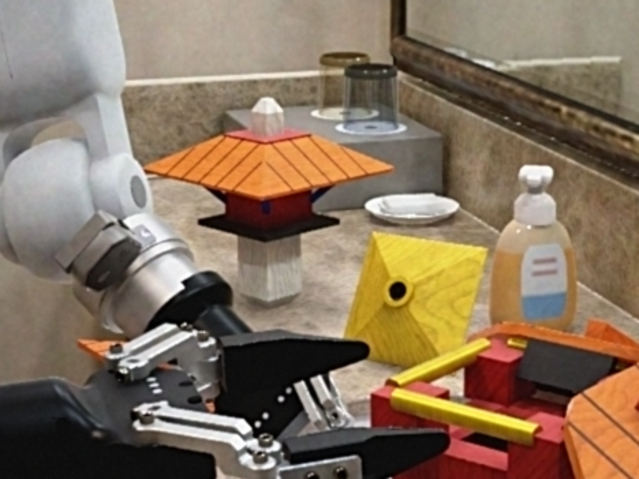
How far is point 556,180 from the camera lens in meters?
1.74

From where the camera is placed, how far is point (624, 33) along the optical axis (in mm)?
1532

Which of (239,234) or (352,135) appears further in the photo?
(352,135)

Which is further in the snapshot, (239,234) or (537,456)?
(239,234)

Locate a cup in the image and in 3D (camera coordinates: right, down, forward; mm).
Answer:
(381, 98), at (75, -171, 2027)

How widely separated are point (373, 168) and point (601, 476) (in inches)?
36.49

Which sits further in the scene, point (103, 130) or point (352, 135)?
point (352, 135)

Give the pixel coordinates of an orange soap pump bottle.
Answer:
(529, 258)

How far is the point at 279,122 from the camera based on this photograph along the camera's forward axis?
5.236ft

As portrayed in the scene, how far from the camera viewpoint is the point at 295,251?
1.63m

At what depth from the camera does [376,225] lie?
1.95 meters

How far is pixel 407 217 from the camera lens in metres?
1.93

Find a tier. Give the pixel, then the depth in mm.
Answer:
[258,212], 1587 mm

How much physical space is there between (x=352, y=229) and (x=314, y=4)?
417mm

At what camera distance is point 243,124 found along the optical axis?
2.10 metres

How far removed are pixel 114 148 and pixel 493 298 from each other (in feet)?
1.82

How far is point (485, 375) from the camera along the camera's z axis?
821mm

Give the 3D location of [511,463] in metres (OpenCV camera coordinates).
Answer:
(0.083, 0.097, 0.726)

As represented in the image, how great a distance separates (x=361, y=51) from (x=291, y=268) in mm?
691

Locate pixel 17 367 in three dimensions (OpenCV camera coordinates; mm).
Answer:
(-400, 170, 2231)
